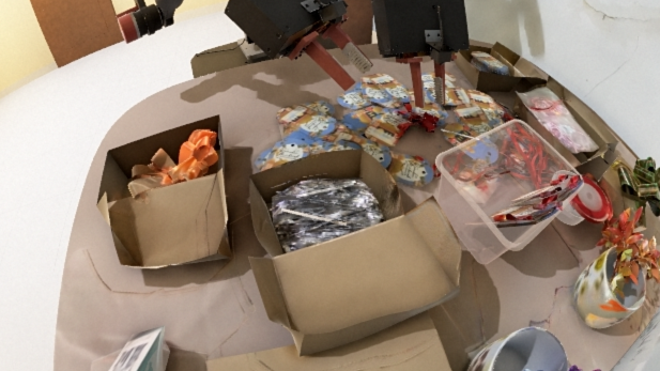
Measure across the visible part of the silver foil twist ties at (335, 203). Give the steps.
Physical size ~ 12.9 cm
Endpoints: (274, 224), (372, 191)
Size in the image = sqrt((372 - 274)**2 + (224 - 191)**2) = 103 px
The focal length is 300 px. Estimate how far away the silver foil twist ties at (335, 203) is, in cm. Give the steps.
Distance = focal length * physical size / size in the image = 300 * 12.9 / 103 = 37.6 cm
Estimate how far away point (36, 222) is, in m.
0.92
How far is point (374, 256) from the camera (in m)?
0.27
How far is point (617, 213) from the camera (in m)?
0.27
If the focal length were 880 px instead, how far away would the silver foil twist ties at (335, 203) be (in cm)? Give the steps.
Distance = focal length * physical size / size in the image = 880 * 12.9 / 103 = 110.2 cm
